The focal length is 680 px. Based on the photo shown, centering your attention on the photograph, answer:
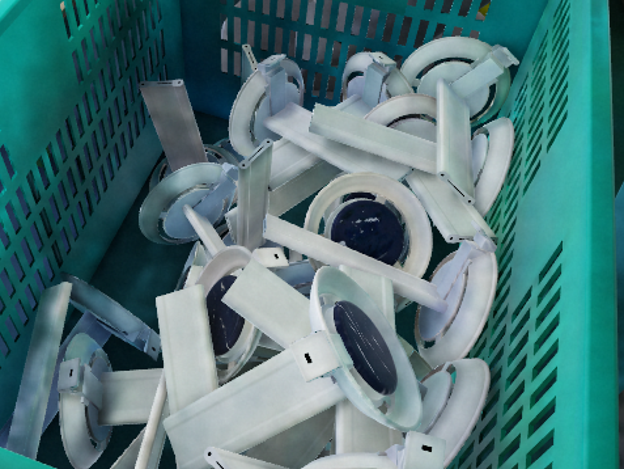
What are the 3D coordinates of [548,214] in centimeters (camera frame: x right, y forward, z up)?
(17.1, 53.4, 1.7)

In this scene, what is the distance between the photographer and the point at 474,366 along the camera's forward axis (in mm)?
571

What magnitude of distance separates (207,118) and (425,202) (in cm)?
42.2

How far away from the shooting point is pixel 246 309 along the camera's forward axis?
0.56m

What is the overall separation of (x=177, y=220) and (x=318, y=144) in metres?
0.19

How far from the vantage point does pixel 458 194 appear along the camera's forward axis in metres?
0.72

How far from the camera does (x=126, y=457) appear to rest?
596 millimetres

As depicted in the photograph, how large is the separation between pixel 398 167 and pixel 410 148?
2.6 centimetres

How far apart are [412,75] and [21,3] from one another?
474 mm

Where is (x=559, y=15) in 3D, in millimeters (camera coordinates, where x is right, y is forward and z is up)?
(236, 690, 214)

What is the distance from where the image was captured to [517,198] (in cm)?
65.8

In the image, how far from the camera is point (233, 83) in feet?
3.14

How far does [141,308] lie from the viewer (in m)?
0.82

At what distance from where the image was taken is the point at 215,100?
3.260 ft

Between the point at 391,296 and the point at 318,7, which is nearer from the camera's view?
the point at 391,296

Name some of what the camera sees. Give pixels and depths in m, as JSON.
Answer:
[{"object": "white plastic fitting", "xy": [440, 301], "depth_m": 0.654}]
